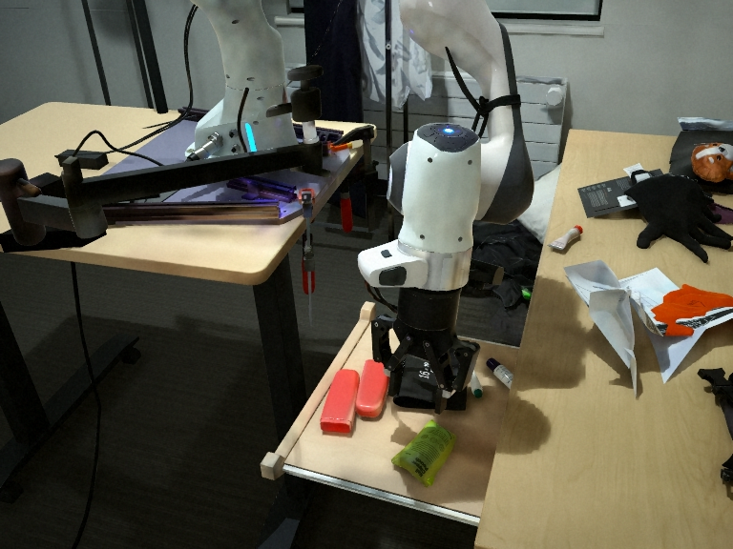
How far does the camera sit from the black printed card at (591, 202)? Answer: 1.33 m
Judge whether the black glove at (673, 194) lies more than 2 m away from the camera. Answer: No
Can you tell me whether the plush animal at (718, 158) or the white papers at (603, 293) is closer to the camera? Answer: The white papers
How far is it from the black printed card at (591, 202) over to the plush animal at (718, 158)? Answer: 0.26 m
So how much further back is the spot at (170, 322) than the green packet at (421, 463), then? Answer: 1.50 m
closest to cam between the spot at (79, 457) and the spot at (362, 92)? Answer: The spot at (79, 457)
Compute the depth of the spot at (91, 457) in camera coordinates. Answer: 1.86 m
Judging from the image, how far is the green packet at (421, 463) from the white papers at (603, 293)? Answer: 0.32 m
